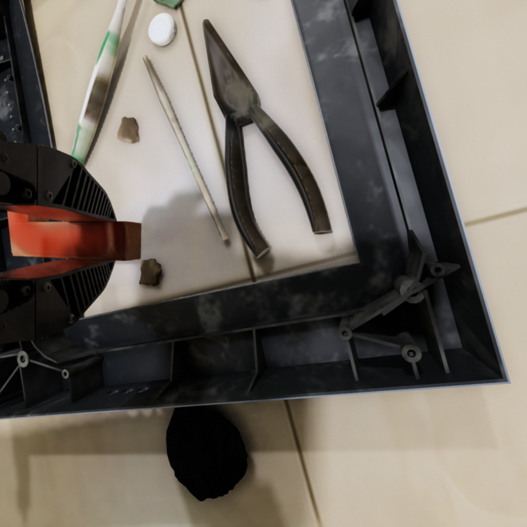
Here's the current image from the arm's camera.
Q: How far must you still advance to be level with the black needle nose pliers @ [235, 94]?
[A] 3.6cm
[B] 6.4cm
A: [A]
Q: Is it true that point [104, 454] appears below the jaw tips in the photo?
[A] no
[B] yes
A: [B]
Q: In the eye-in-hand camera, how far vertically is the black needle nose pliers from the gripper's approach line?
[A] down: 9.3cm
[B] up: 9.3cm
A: [B]
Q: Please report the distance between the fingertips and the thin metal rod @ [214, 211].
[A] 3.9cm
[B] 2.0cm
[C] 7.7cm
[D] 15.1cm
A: [C]
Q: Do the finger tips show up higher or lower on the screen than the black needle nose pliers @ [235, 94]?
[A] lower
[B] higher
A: [A]
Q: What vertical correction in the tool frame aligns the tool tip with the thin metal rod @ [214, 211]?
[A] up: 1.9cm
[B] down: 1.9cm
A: [A]
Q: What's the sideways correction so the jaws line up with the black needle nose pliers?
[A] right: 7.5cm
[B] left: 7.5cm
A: [A]
